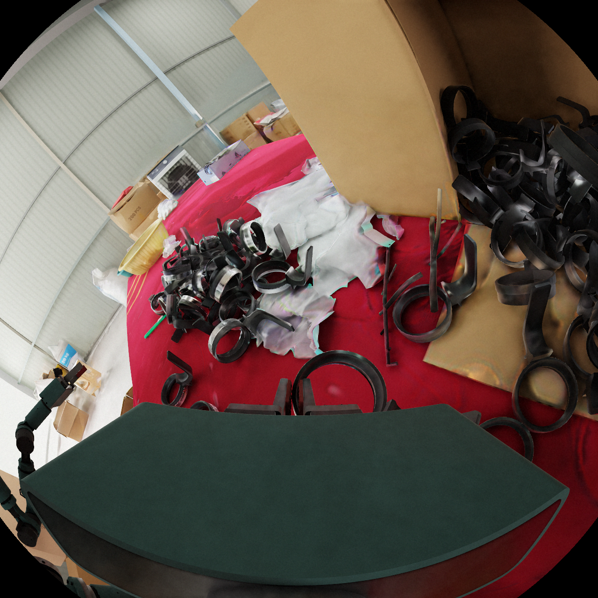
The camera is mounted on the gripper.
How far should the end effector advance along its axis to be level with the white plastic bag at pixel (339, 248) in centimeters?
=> Approx. 21.5 cm.
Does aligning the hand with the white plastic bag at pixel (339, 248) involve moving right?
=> Yes.
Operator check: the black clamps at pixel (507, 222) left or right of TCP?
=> Right.
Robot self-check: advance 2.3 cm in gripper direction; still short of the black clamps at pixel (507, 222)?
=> Yes.
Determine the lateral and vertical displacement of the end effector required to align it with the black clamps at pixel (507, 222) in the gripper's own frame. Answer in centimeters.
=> Right 25.7 cm / up 15.9 cm.
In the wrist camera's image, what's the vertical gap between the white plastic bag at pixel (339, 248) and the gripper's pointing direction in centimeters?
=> Up 14.0 cm.
